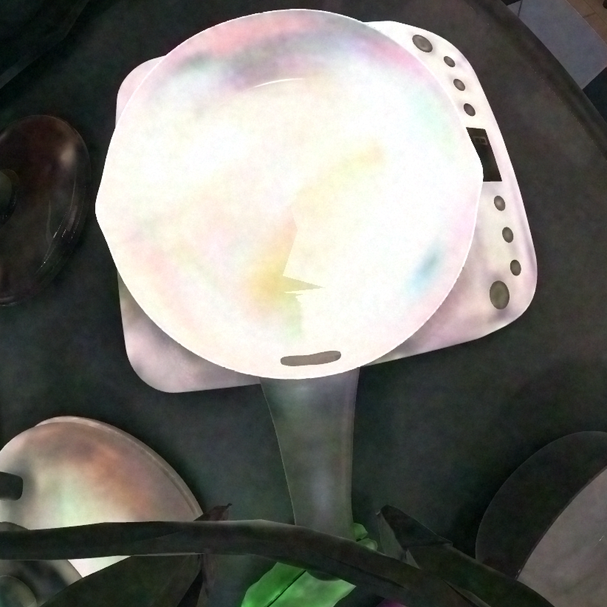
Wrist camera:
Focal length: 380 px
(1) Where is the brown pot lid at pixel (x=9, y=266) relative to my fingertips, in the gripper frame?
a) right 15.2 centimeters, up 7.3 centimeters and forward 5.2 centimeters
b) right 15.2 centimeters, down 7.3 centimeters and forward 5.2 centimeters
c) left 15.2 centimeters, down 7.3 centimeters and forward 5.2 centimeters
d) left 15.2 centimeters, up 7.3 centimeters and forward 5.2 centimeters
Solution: d)
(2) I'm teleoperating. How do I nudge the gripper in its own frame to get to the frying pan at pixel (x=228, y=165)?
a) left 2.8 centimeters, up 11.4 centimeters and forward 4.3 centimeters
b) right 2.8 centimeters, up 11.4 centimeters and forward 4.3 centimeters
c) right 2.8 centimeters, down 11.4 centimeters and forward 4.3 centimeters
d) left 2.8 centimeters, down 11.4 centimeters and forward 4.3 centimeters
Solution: a)
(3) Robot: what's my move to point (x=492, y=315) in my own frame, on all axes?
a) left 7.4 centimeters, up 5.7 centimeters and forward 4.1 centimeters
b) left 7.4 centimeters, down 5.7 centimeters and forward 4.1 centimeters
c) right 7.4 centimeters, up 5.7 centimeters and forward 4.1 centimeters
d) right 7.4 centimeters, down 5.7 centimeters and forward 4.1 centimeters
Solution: c)
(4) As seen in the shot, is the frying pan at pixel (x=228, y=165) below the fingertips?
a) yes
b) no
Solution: b)
